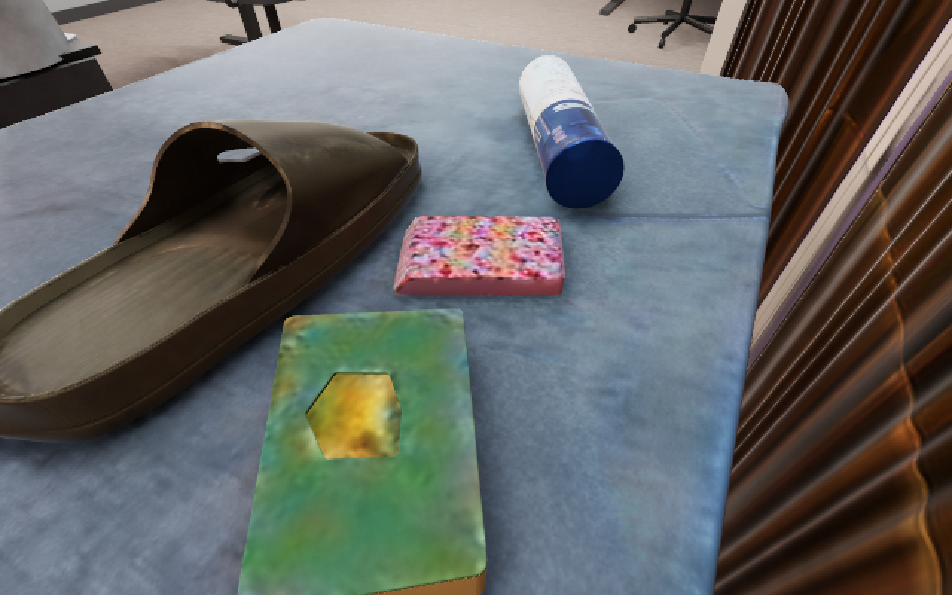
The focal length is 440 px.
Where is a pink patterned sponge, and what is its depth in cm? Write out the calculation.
Pixel: (515, 249)
Edges: (400, 255), (563, 255)
Size in the image = 563 − 400 = 163 px
True size ≈ 10.1 cm
Depth = focal length × true size ÷ size in the image = 440 × 10.1 ÷ 163 = 27.3 cm
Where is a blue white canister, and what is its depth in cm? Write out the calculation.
Pixel: (564, 116)
Edges: (535, 146), (597, 116)
Size in the image = √((597 − 535)² + (146 − 116)²) = 69 px
True size ≈ 4.9 cm
Depth = focal length × true size ÷ size in the image = 440 × 4.9 ÷ 69 = 31.2 cm
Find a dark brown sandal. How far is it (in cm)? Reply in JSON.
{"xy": [327, 208], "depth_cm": 25.2}
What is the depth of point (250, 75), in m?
0.523
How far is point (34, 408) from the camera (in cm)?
17.7
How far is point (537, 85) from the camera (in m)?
0.378
